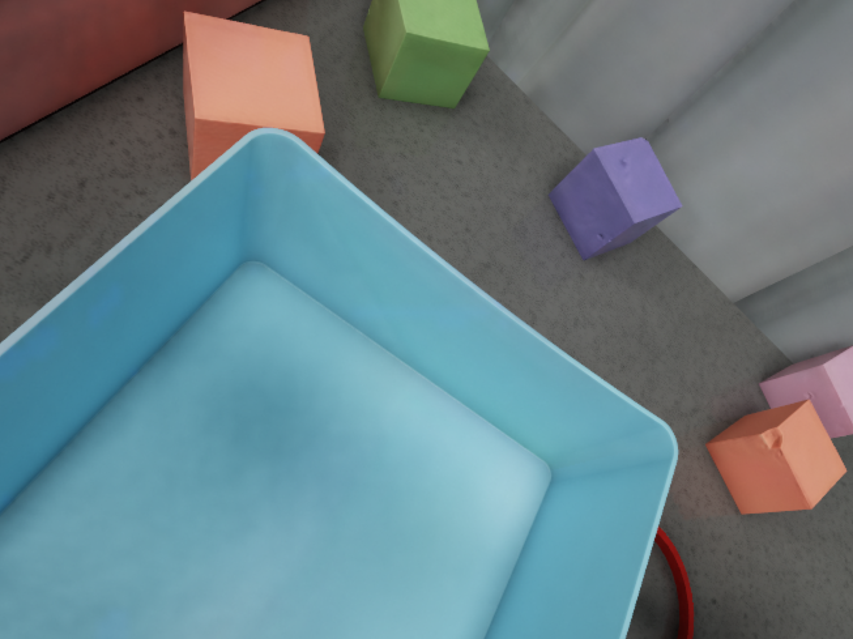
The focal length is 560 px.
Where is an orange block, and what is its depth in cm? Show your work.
Pixel: (792, 475)
Edge pixels: (727, 488), (828, 436)
Size in pixels = √((828 − 727)² + (488 − 436)²) = 114 px
Physical size ≈ 8.3 cm
Distance from the camera = focal length × physical size ÷ size in pixels = 560 × 8.3 ÷ 114 = 40.8 cm
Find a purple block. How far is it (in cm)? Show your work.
Pixel: (635, 188)
Edge pixels: (563, 222), (662, 168)
Size in pixels = √((662 − 563)² + (222 − 168)²) = 113 px
Physical size ≈ 8.4 cm
Distance from the camera = focal length × physical size ÷ size in pixels = 560 × 8.4 ÷ 113 = 41.6 cm
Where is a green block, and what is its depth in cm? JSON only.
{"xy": [419, 49], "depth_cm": 36.5}
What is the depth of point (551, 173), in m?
0.460
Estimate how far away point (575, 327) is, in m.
0.421
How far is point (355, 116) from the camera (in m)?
0.385
